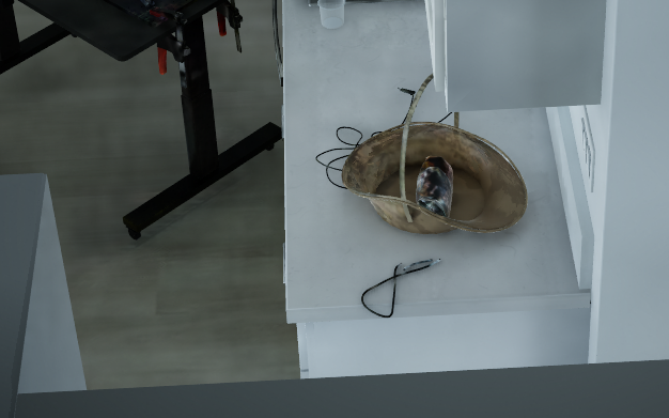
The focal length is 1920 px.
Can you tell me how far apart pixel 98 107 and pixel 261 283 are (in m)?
1.034

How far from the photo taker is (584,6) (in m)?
3.672

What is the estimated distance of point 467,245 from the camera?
167.54 inches

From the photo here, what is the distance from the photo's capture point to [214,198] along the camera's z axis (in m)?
5.883

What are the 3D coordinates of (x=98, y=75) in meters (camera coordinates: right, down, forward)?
(-0.783, -0.444, 6.394)

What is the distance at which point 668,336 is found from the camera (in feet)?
13.429

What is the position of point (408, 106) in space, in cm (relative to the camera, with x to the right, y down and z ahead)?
(18.0, -24.8, 464.8)

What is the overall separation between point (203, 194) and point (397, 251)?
5.718 ft

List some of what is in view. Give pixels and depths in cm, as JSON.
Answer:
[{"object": "brown basket", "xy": [368, 170], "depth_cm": 440.7}, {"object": "small clear container", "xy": [336, 12], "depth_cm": 487.2}]

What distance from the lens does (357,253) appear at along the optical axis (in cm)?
425.1

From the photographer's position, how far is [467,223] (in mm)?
4215

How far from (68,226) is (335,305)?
187.5 centimetres

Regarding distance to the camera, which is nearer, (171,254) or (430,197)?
(430,197)

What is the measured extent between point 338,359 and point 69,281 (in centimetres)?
159.5

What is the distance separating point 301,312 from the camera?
4130mm

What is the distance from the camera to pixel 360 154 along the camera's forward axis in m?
4.425

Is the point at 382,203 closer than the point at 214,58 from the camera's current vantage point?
Yes
